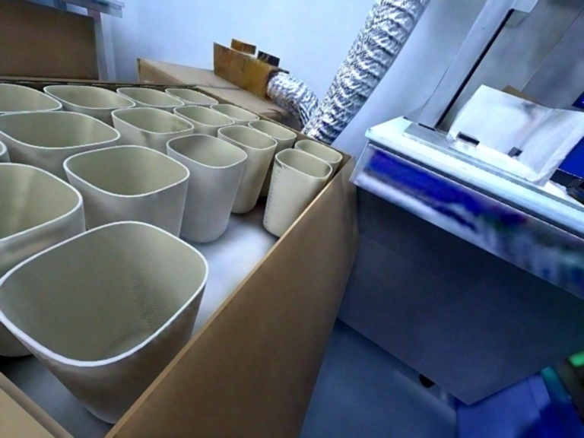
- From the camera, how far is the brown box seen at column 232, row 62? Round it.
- Approximately 99 cm
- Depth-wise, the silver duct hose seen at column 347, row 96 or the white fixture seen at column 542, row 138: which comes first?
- The white fixture
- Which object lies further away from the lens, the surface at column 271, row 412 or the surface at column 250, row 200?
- The surface at column 250, row 200
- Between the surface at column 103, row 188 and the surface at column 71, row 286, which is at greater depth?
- The surface at column 103, row 188
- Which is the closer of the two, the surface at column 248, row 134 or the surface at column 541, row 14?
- The surface at column 248, row 134
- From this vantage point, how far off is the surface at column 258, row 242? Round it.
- Approximately 49 cm
